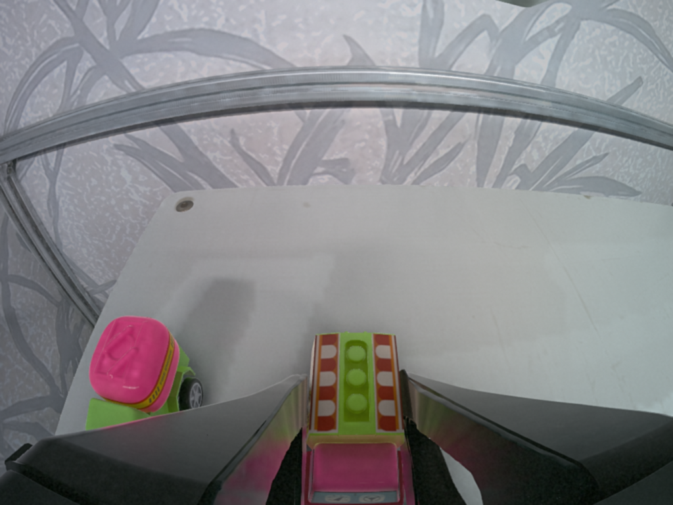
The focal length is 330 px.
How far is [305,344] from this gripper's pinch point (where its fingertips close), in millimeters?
38

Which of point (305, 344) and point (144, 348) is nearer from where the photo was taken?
point (144, 348)

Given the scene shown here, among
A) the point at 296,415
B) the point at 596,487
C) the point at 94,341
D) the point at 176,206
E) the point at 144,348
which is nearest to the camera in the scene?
the point at 596,487

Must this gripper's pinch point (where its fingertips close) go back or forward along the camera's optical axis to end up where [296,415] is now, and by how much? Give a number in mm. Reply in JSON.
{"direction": "back", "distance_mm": 30}

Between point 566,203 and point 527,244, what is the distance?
0.071 metres

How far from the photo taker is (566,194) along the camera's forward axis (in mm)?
201

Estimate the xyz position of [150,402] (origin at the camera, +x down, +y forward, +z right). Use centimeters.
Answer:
(4.2, 7.7, -5.3)

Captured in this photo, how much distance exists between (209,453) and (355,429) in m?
0.050

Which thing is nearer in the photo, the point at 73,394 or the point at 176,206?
the point at 73,394

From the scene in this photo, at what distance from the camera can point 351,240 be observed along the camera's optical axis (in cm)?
16.5

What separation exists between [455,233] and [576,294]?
2.90 inches

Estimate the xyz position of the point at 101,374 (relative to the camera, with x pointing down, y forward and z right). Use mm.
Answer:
(34, 73, -66)

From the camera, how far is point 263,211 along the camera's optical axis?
0.184m

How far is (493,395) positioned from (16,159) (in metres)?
0.573

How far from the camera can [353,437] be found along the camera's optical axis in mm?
69

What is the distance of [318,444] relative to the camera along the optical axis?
7.0cm

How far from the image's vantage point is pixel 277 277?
5.81 inches

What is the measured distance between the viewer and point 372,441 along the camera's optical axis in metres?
0.072

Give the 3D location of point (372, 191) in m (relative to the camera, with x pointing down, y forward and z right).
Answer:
(-0.037, 0.197, 0.022)

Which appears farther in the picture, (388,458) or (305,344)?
(305,344)

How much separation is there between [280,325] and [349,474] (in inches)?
2.89

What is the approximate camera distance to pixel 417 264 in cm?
15.3

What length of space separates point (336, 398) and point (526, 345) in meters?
0.090

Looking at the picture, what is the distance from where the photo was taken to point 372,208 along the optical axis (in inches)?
7.25

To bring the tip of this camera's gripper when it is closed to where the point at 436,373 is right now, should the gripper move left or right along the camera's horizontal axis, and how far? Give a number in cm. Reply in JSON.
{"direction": "right", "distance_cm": 3.2}

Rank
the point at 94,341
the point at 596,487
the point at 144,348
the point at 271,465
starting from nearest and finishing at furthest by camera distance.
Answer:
the point at 596,487
the point at 271,465
the point at 144,348
the point at 94,341

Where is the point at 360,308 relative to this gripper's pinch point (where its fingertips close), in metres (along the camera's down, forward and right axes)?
(-0.019, 0.046, 0.005)
